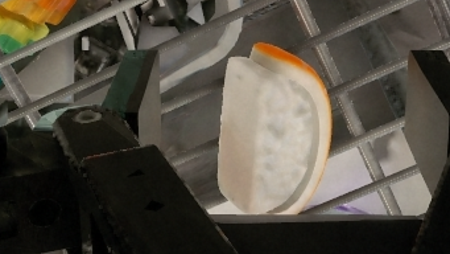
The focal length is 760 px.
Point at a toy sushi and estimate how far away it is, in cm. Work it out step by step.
Pixel: (265, 155)
Edges: (220, 126), (330, 133)
Size in the image = sqrt((330 - 220)^2 + (133 - 126)^2) = 110 px
Real size: about 3.7 cm
Distance = focal length * real size / size in the image = 760 * 3.7 / 110 = 25.6 cm
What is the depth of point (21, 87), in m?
0.272
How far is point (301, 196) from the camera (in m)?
0.255
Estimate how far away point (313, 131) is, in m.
0.254
